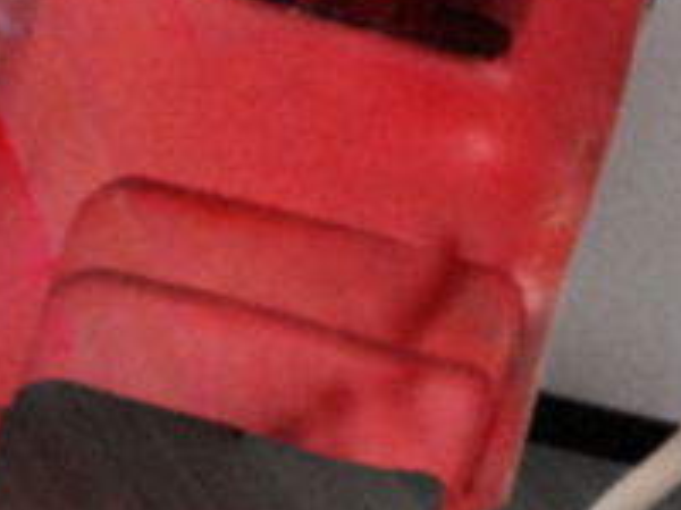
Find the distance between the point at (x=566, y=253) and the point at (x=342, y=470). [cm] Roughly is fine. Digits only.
38
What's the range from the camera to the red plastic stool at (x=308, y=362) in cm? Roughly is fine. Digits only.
228
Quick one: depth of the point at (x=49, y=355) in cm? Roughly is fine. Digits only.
223
